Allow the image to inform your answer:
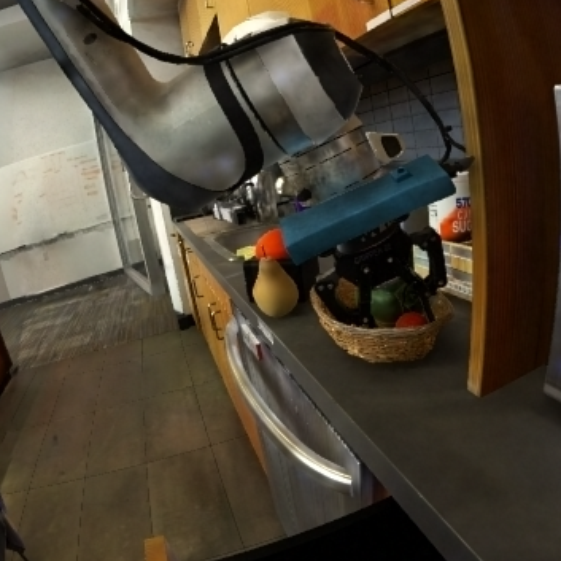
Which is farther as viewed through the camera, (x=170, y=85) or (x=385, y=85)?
(x=385, y=85)

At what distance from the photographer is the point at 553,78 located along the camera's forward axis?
289 millimetres

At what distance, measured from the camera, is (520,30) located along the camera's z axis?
10.47 inches

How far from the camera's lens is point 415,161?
29.1 centimetres

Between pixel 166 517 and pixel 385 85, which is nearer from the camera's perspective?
pixel 385 85

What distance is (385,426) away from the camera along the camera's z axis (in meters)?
0.324

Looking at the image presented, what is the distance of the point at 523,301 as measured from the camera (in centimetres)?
32.6

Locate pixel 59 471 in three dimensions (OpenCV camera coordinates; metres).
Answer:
(-1.030, 0.865, 1.499)

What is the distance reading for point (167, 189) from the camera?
0.270m

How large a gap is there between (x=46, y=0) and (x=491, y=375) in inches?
17.91

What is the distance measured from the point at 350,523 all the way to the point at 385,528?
0.046m

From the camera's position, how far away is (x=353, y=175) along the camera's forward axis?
0.332 metres

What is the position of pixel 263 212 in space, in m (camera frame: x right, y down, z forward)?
(-0.073, -0.291, 1.678)

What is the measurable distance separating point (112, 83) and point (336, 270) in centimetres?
26.7

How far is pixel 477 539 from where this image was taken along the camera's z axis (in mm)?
192

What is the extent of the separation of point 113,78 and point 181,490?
1.498 m

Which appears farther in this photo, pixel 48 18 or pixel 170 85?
pixel 170 85

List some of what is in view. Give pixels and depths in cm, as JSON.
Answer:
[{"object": "door", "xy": [207, 11], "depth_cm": 167.9}]
